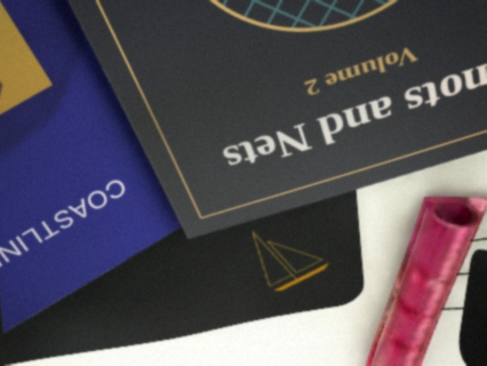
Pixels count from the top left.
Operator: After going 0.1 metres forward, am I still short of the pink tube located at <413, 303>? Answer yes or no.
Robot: Yes
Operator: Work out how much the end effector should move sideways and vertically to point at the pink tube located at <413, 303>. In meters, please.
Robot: 0.127 metres to the right, then 0.138 metres down
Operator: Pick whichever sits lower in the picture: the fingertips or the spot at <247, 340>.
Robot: The spot at <247, 340>
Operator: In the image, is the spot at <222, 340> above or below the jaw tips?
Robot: Below
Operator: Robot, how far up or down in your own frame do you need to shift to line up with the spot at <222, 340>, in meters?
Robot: 0.187 metres down
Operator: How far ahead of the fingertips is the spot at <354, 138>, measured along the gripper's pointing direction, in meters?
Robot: 0.188 metres
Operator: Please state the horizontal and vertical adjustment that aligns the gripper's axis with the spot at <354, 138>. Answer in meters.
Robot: 0.068 metres to the right, then 0.018 metres down
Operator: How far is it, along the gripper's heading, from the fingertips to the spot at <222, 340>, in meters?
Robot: 0.301 metres
